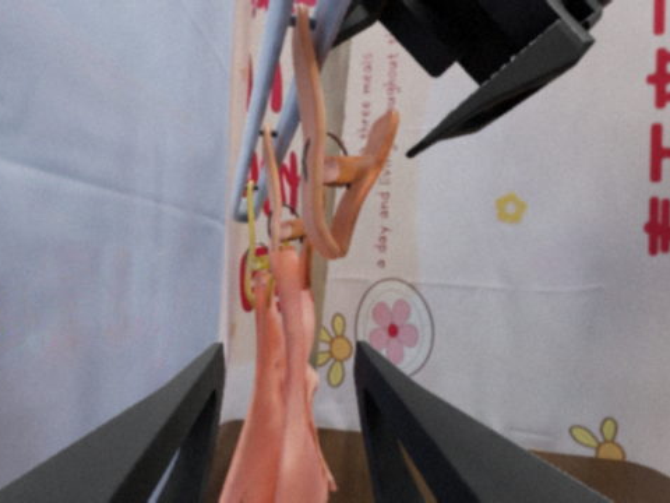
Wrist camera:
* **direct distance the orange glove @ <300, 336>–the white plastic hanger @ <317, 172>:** 2.3 inches
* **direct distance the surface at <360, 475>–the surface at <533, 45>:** 18.6 inches
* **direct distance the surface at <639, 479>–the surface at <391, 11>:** 24.2 inches
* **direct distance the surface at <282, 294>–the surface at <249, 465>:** 4.3 inches
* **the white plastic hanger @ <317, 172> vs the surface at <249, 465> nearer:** the white plastic hanger @ <317, 172>
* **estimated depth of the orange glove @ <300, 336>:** 4.8 inches
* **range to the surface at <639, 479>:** 19.1 inches
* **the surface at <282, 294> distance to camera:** 4.5 inches
